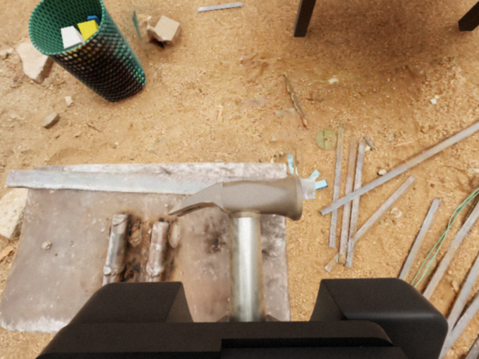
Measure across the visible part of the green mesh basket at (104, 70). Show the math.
True size ~ 18.6 cm
Edge pixels: (58, 65), (119, 28)
Size in pixels = sqrt((119 - 58)**2 + (65 - 28)**2) = 71 px
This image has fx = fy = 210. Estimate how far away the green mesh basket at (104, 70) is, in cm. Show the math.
Depth = focal length * true size / size in pixels = 210 * 18.6 / 71 = 55.0 cm
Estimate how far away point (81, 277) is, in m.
0.195
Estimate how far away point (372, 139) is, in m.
0.659
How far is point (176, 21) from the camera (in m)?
0.755
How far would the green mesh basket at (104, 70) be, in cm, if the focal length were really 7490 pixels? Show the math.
Depth = focal length * true size / size in pixels = 7490 * 18.6 / 71 = 1962.2 cm
